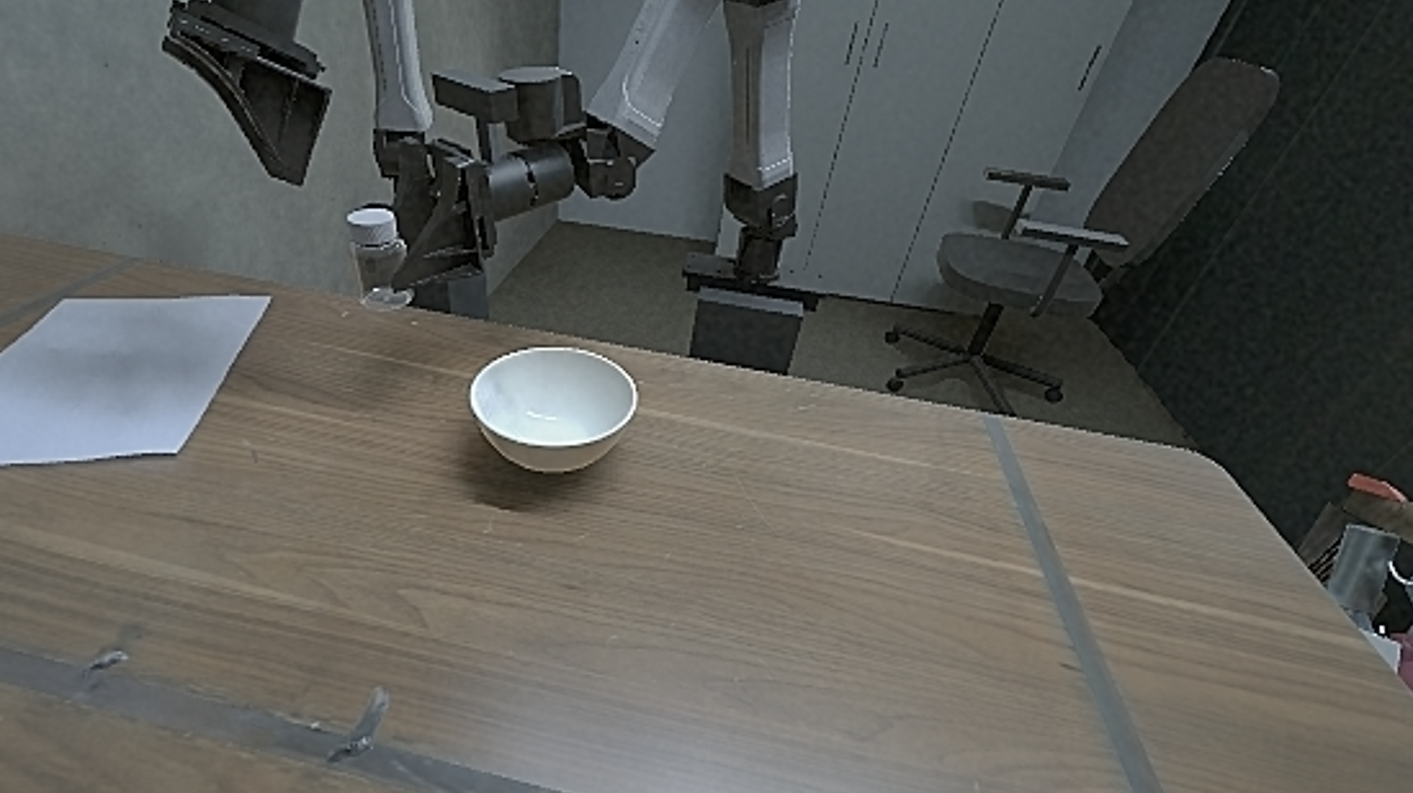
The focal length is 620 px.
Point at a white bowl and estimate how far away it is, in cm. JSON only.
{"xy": [575, 405], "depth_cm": 58.5}
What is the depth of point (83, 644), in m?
0.381
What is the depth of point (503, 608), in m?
0.424
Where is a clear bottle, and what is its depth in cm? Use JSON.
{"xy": [387, 258], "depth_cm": 51.7}
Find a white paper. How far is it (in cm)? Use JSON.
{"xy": [122, 366], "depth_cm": 60.6}
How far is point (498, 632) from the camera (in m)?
0.409
